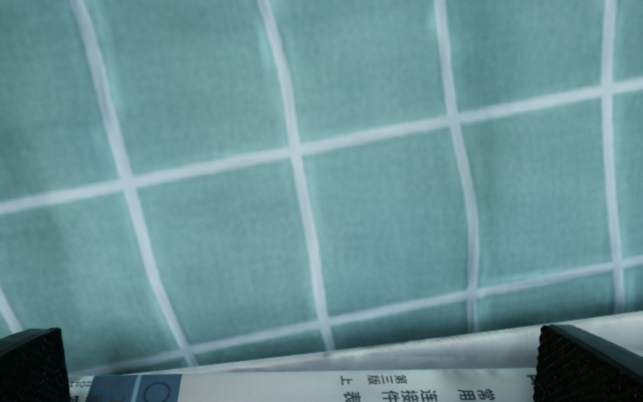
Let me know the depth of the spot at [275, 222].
roughly 133 mm
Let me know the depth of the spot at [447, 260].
roughly 140 mm
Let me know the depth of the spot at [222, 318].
roughly 140 mm
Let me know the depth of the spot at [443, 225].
roughly 136 mm
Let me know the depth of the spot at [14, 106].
roughly 119 mm
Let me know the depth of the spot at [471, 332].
roughly 148 mm
